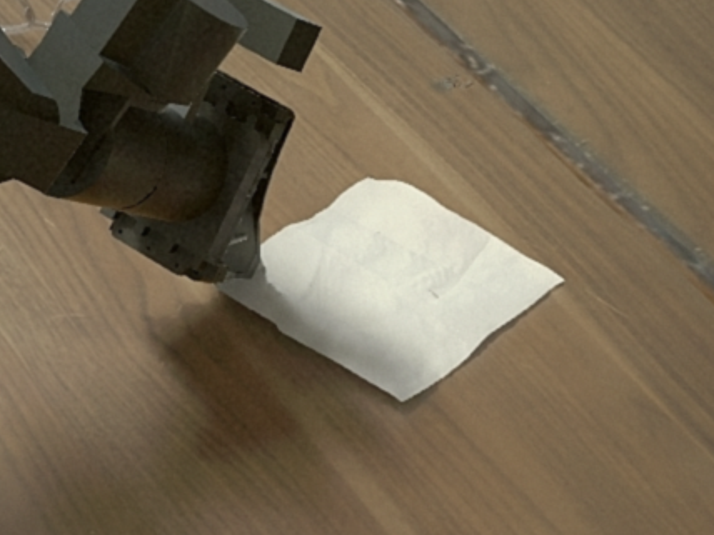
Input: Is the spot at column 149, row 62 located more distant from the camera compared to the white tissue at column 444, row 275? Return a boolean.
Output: false
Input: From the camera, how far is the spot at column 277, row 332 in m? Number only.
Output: 1.45
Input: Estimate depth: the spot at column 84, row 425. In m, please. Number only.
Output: 1.39
